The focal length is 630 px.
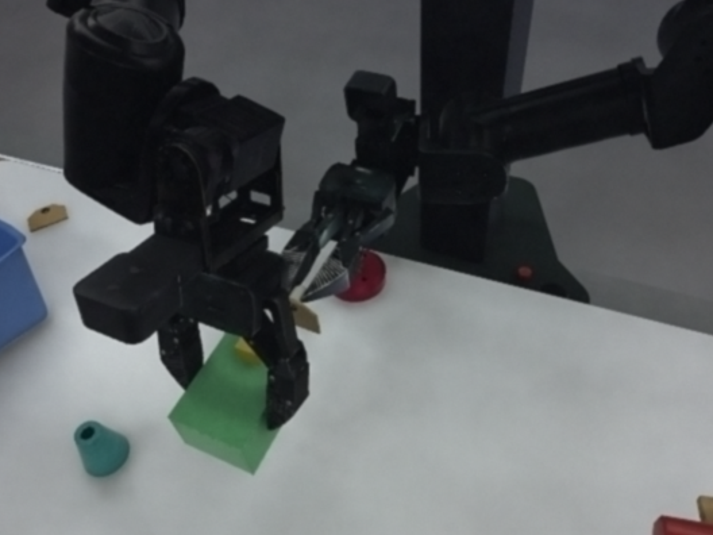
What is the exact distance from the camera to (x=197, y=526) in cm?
59.7

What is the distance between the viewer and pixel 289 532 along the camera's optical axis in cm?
58.7

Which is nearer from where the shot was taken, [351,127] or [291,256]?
[291,256]

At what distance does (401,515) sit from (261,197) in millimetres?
1574

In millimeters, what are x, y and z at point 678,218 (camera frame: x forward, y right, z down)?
(1851, 946, -145)

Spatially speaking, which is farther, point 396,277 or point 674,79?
point 396,277

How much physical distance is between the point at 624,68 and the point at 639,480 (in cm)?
41.7

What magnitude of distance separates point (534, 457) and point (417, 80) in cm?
201.2

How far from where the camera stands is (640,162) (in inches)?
79.38

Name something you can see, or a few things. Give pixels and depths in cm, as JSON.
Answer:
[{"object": "vase", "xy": [108, 454], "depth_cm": 62.5}, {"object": "brown tag", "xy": [39, 220], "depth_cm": 89.4}]

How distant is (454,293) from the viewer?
0.755 m

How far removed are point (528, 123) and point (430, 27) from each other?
0.407 metres

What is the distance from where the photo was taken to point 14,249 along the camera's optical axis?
71.1 centimetres

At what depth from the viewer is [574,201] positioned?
1.927 m

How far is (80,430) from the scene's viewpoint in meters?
0.617

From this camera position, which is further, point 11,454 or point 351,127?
point 351,127

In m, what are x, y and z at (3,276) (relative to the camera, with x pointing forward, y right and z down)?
(0.712, -0.406, 0.010)

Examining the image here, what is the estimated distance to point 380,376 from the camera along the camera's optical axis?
0.689 meters
